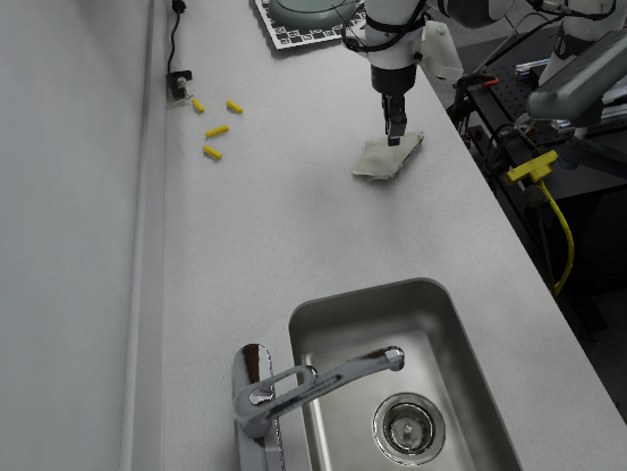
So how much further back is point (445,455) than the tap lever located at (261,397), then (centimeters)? 16.8 cm
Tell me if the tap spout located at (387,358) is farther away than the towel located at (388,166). no
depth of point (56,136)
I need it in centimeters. 60.8 cm
